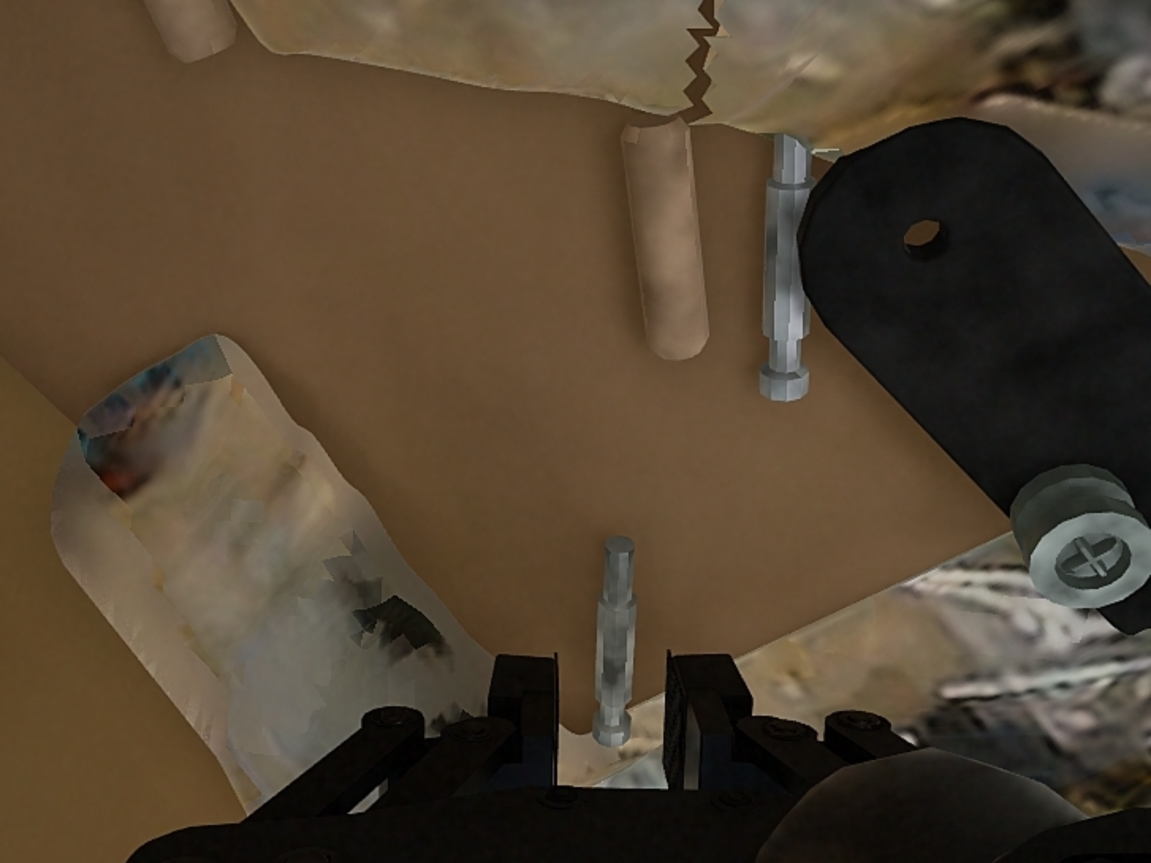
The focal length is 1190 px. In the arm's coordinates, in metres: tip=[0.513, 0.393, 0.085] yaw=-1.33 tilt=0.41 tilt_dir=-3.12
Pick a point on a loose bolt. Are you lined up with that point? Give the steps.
Loose bolt: at (619, 657)
Going straight down, the gripper lands at: (612, 650)
Gap right in the picture ≈ 0.002 m
Gap up in the picture ≈ -0.001 m
Picture right, in the arm's axes = (cos(yaw), sin(yaw)) = (cos(-1.33), sin(-1.33)) = (0.238, -0.971)
Picture up, in the arm's axes = (-sin(yaw), cos(yaw)) = (0.971, 0.238)
Move = gap right · picture right + gap up · picture up = 0.002 · (0.238, -0.971) + (-0.001) · (0.971, 0.238) = (0.000, -0.002) m
Target = tip + move = (0.513, 0.393) + (0.000, -0.002) = (0.513, 0.391) m
Length of the move = √(0.000² + (-0.002)²) = 0.002 m
Lined up (within 0.02 m)? 0.002 < 0.02, so yes
